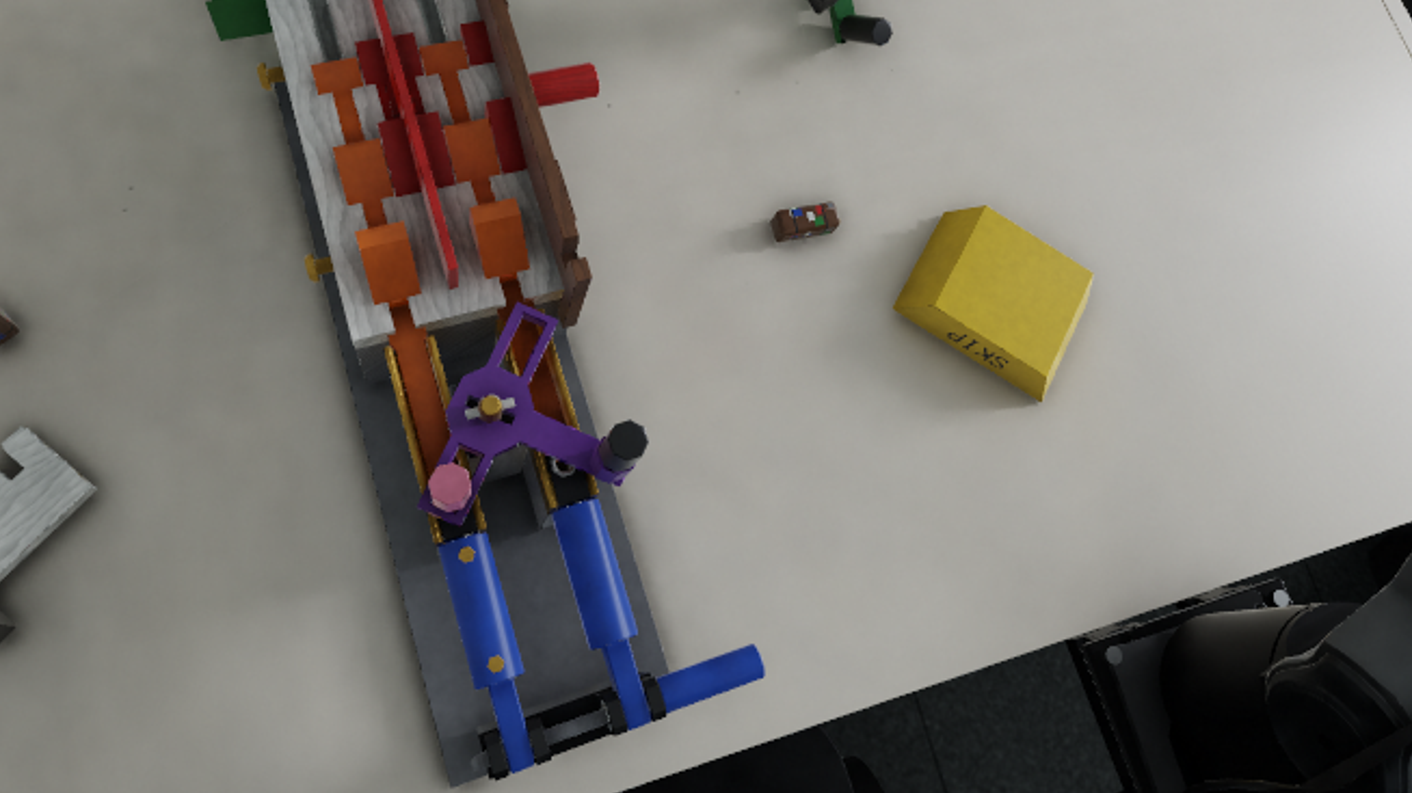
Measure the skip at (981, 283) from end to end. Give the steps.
True size ~ 9.3 cm
Edge pixels: (925, 248), (1070, 339)
Size in the image = sqrt((1070 - 925)**2 + (339 - 248)**2) = 171 px
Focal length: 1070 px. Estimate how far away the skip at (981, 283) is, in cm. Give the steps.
Distance = focal length * true size / size in the image = 1070 * 9.3 / 171 = 58.2 cm
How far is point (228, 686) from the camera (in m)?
0.474
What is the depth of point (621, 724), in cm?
42.1
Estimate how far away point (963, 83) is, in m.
0.658
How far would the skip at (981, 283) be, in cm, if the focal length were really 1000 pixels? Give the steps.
Distance = focal length * true size / size in the image = 1000 * 9.3 / 171 = 54.4 cm
